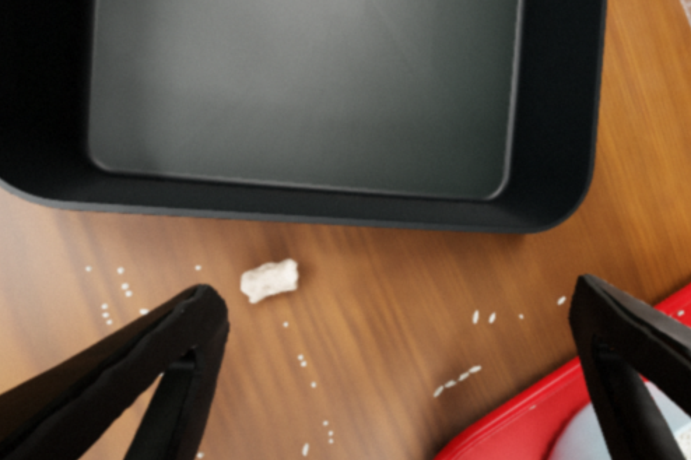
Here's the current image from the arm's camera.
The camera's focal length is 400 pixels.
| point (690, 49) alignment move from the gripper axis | Right by 0.153 m, up by 0.031 m. |
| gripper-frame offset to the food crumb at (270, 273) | Left by 0.046 m, down by 0.031 m, forward by 0.047 m. |
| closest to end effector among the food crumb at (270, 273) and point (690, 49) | The food crumb at (270, 273). |
